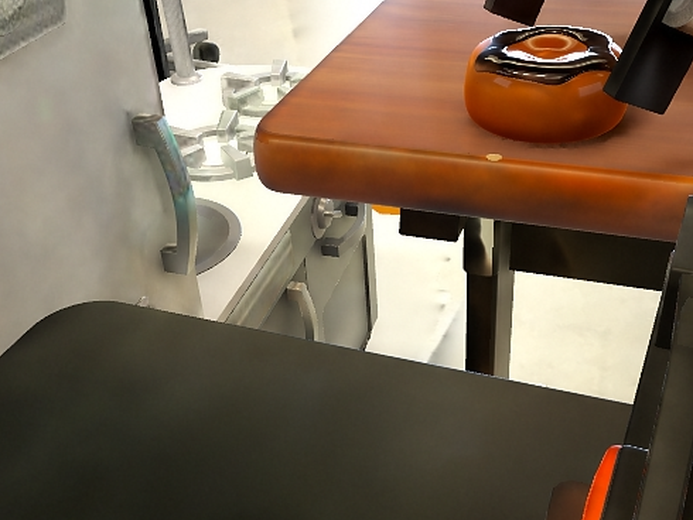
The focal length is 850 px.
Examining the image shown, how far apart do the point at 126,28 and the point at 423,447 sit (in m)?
0.417

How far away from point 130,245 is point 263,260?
9.49 inches

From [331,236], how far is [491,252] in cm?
45.6

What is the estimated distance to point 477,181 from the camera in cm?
29.7

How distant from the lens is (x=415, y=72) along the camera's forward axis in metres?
0.367

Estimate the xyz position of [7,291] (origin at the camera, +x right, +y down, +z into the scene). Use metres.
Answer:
(-0.181, 0.017, 0.465)

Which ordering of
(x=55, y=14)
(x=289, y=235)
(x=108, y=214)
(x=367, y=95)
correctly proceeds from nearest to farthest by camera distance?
(x=367, y=95)
(x=55, y=14)
(x=108, y=214)
(x=289, y=235)

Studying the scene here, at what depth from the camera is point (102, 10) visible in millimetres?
514

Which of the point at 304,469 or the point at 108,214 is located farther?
the point at 108,214

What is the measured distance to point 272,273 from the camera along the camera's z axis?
0.852 m

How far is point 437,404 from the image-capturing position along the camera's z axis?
213mm

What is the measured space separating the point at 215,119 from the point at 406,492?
91.8cm

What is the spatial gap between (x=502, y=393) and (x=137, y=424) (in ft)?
0.303

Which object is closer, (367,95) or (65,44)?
(367,95)

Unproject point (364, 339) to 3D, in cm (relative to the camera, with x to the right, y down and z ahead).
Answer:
(2.6, 11.8, 125.9)

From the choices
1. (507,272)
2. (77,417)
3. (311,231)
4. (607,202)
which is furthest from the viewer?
(311,231)

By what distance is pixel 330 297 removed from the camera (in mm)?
1076

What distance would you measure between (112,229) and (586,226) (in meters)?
0.348

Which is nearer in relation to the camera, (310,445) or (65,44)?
(310,445)

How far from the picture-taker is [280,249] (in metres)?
0.869

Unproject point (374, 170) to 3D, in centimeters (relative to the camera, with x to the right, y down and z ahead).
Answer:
(1.0, -3.2, 30.9)

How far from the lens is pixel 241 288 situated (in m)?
0.763

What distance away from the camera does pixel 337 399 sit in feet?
0.713
